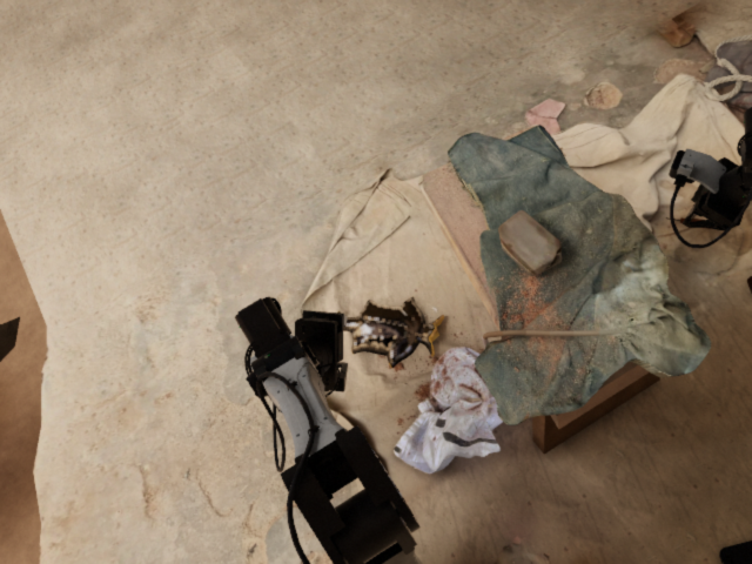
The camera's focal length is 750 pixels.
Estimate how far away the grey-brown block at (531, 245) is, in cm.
102.7
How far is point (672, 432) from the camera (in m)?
1.106
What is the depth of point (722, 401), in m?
1.113
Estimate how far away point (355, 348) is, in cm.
132.1
